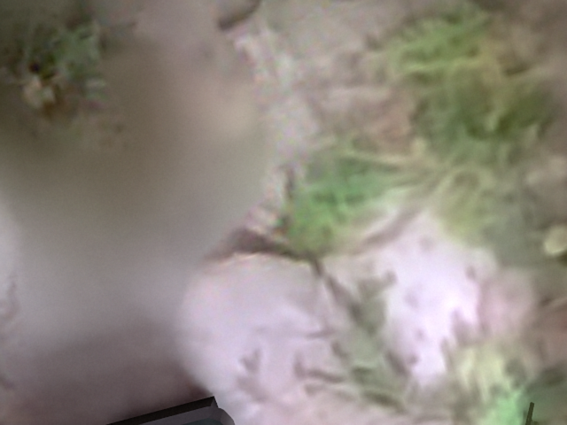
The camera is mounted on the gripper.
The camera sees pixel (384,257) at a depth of 11.2 inches.
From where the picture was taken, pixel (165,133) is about 11.1 inches away.
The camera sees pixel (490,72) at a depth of 10.5 inches.
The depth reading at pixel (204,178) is 11.2 inches.
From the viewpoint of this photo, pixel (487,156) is 10.8 inches away.
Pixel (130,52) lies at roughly 10.9 inches from the camera.
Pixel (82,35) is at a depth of 10.8 inches.
